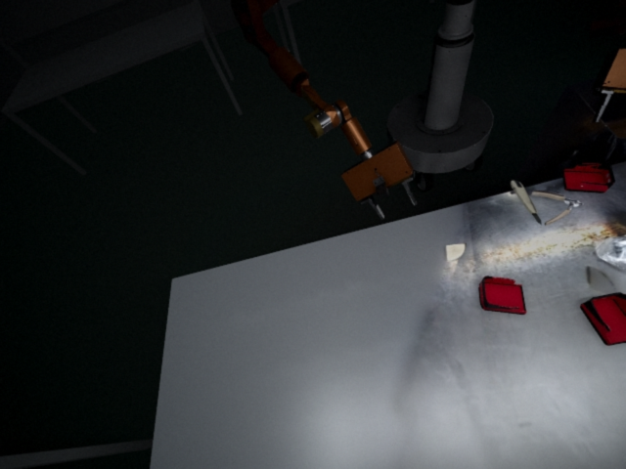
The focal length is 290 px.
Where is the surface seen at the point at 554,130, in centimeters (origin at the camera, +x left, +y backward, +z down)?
(-97.3, -116.0, -42.0)

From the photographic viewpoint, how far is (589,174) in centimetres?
85.5

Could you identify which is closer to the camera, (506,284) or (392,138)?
(506,284)

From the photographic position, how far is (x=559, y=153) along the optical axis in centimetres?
114.8

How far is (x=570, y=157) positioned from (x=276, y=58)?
115.1 centimetres

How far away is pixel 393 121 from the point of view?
1.655 m

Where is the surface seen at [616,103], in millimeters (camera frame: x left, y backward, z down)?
(-1201, -1136, -520)

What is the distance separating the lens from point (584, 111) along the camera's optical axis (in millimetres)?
1004

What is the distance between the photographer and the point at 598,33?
956 mm

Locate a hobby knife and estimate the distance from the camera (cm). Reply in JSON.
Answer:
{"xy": [520, 191], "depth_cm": 86.7}

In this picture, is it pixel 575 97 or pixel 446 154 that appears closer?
pixel 575 97

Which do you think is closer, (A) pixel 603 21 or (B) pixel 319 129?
(B) pixel 319 129

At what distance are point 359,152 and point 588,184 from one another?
674 millimetres

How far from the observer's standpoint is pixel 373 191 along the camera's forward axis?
0.735 metres

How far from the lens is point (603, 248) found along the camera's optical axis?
2.412ft

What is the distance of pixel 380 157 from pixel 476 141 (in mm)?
1053

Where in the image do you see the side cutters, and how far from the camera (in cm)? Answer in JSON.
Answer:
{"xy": [545, 194], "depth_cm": 84.7}

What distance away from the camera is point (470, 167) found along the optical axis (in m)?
1.713
